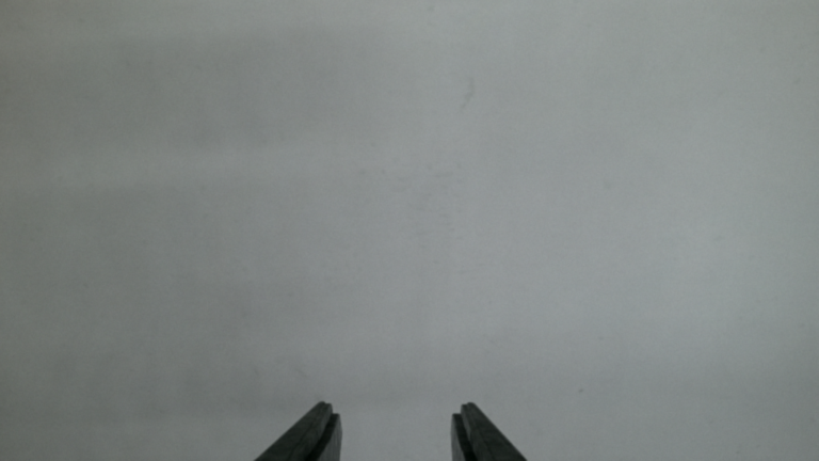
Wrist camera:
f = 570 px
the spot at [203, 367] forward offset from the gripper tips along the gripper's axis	3 in
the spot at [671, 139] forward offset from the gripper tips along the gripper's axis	4 in
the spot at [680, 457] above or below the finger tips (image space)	below
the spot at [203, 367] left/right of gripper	left
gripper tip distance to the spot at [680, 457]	8 in
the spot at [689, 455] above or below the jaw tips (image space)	below
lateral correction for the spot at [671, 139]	right: 4 in
